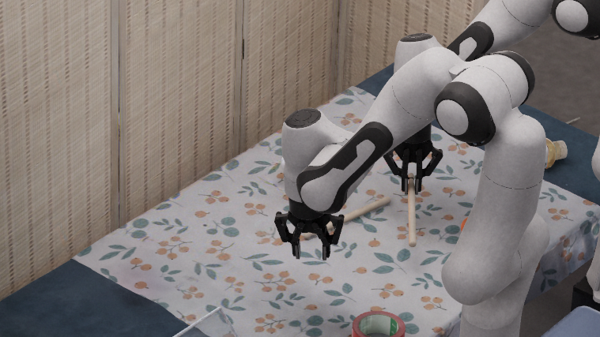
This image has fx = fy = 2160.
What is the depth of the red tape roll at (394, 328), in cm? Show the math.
Real size ≈ 10.2 cm
Edges: (352, 323), (404, 323)
Apparent size = 404 - 352 = 52 px
Depth = focal length · real size / apparent size = 2160 · 10.2 / 52 = 423.7 cm
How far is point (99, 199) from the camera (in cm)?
461.8
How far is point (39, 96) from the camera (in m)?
4.292
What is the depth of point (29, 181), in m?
4.346
